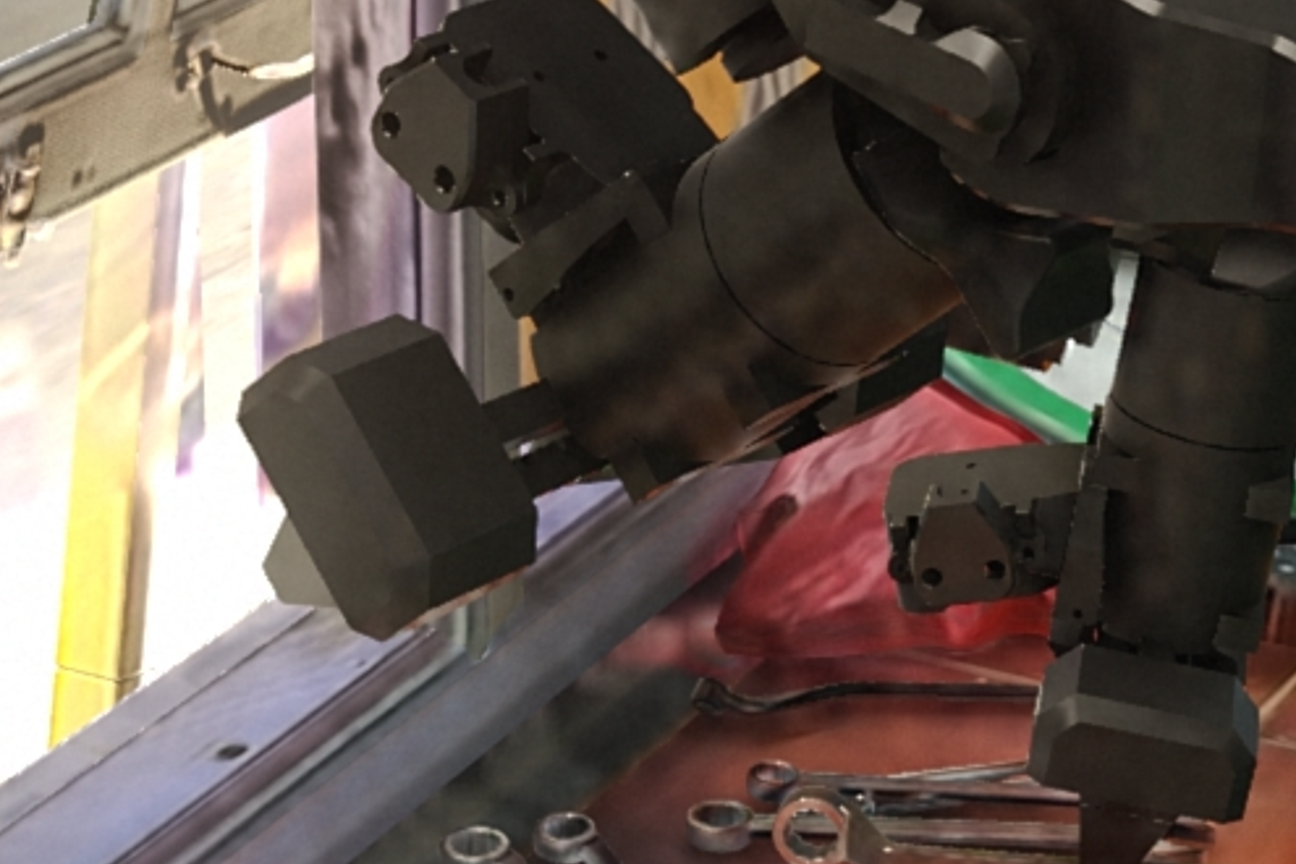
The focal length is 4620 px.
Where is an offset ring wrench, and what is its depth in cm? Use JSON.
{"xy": [577, 831], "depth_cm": 149.2}
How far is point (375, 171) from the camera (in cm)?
144.5
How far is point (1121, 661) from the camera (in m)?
1.29
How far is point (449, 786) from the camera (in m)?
1.59
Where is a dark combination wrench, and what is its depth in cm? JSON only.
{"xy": [789, 784], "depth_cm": 154.1}
